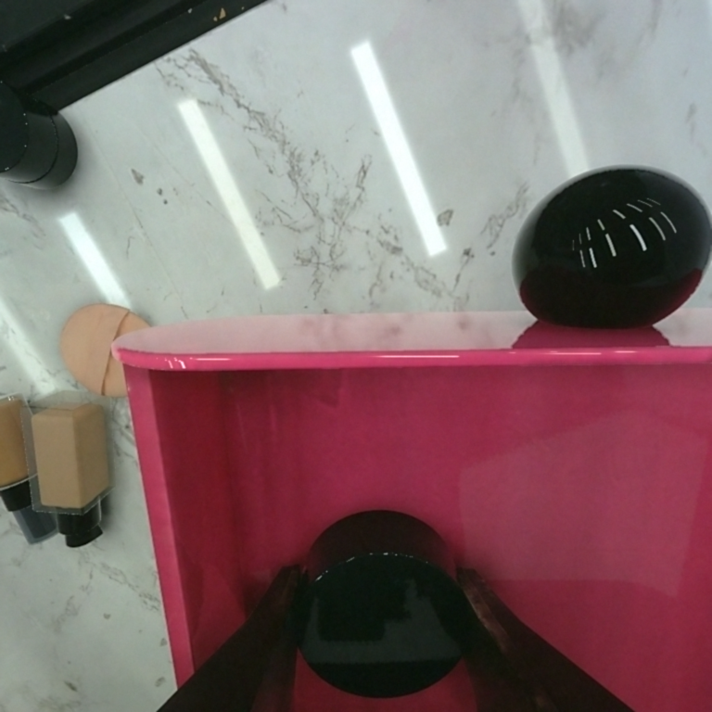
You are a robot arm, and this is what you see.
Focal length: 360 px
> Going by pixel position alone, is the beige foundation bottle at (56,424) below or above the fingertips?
above
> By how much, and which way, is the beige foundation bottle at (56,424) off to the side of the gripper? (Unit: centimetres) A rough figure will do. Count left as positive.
+18
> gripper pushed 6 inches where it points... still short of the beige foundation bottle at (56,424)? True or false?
false
